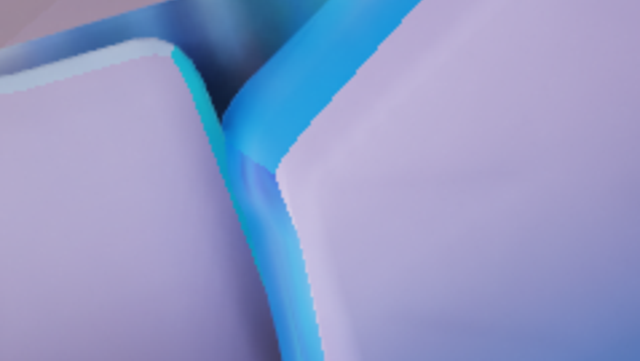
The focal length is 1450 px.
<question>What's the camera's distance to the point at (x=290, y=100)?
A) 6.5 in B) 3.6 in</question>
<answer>A</answer>
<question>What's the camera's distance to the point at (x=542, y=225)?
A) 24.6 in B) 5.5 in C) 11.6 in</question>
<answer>B</answer>
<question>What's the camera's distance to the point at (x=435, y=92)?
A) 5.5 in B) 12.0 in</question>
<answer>A</answer>
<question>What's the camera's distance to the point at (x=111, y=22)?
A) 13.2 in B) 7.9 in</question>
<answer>B</answer>
